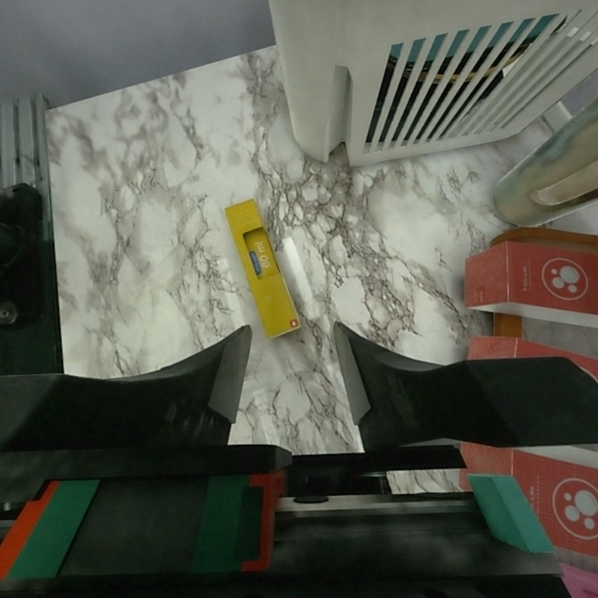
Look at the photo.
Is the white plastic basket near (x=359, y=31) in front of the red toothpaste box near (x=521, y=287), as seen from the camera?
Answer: yes
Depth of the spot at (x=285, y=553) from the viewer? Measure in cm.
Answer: Roughly 2.4 cm from the viewpoint.
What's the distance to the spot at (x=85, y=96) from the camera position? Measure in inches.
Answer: The depth is 13.1 in.
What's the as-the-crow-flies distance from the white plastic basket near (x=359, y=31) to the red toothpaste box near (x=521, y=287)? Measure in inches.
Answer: My estimate is 9.2 in.
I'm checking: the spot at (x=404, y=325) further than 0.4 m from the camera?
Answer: no
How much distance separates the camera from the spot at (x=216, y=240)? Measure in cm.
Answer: It's roughly 24.9 cm from the lens.
